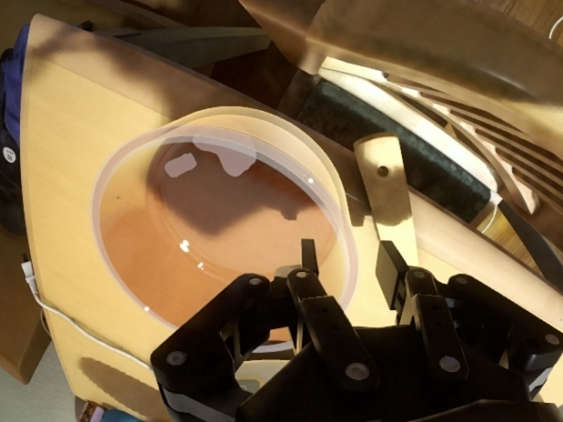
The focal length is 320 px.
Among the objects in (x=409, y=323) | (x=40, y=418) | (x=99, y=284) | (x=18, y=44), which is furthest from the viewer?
(x=40, y=418)

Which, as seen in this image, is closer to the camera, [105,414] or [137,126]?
[137,126]

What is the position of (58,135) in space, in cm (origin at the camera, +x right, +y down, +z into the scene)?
(-18.1, -6.0, 21.0)

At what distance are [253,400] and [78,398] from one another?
95.1cm

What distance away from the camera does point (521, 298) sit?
0.22 m

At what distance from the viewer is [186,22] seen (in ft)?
2.74

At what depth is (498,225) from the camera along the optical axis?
3.343ft

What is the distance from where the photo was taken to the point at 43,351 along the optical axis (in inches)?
24.18

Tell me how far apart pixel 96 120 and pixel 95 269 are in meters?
0.17

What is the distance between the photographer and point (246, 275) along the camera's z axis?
12.2 cm

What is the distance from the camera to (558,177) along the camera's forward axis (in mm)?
194

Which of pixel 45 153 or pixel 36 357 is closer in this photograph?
pixel 45 153

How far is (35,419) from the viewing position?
0.54 m

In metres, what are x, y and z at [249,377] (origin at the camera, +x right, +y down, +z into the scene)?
(-0.030, 0.151, 0.261)

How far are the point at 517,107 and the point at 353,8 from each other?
0.05 meters

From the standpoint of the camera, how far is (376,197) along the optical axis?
18.6cm

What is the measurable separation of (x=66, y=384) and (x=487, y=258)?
3.325ft

